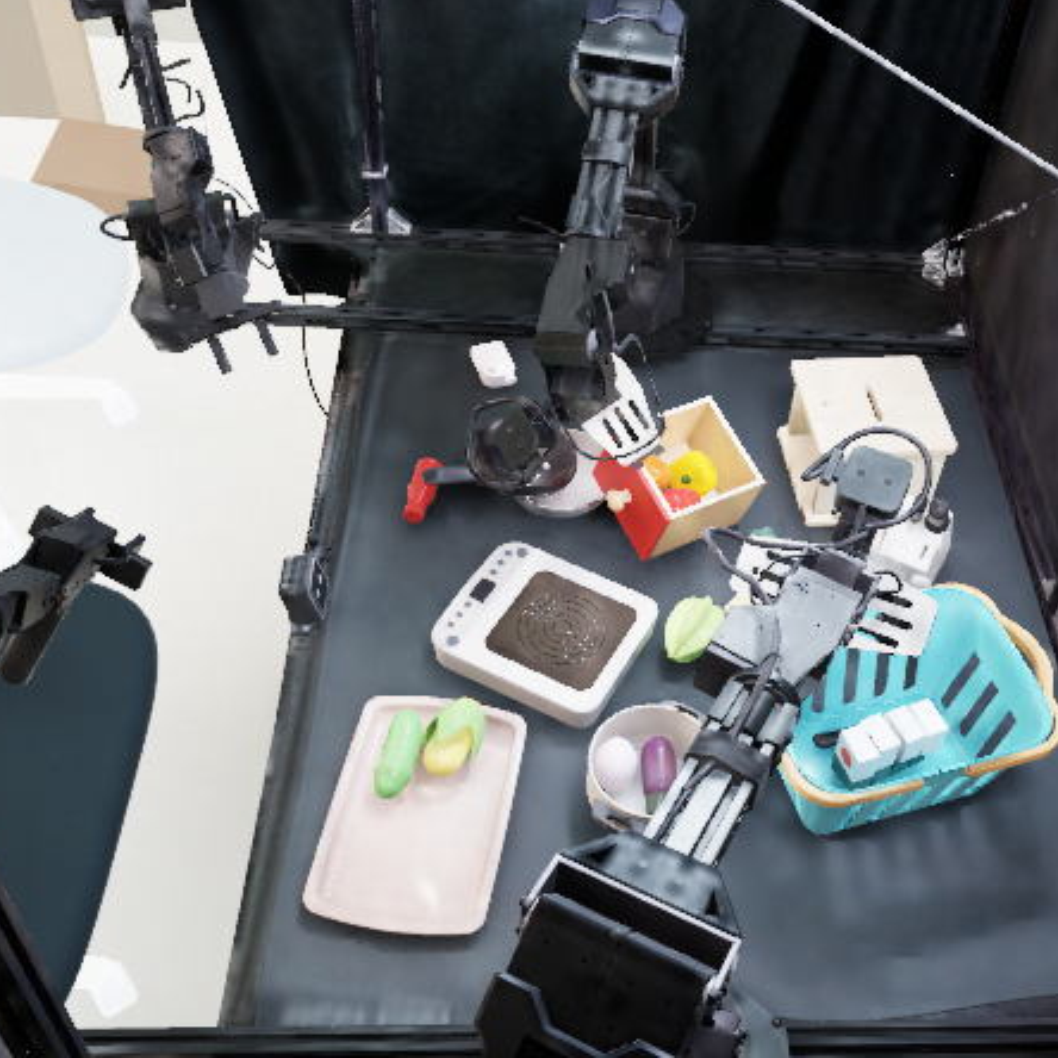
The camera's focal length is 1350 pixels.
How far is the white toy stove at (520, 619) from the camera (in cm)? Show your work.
Real span ≈ 18.0 cm
Endpoints: (460, 591), (626, 669)
Span in pixels = sqrt((626 - 460)^2 + (669 - 591)^2) = 183 px
Distance = focal length * real span / span in pixels = 1350 * 18.0 / 183 = 132.8 cm
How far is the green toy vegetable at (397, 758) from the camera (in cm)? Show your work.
Real span ≈ 8.1 cm
Endpoints: (384, 797), (414, 712)
Span in pixels = sqrt((414 - 384)^2 + (797 - 712)^2) = 90 px
Distance = focal length * real span / span in pixels = 1350 * 8.1 / 90 = 121.5 cm
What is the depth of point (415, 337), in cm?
160.1
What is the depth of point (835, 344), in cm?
166.0
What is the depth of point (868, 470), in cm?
96.2
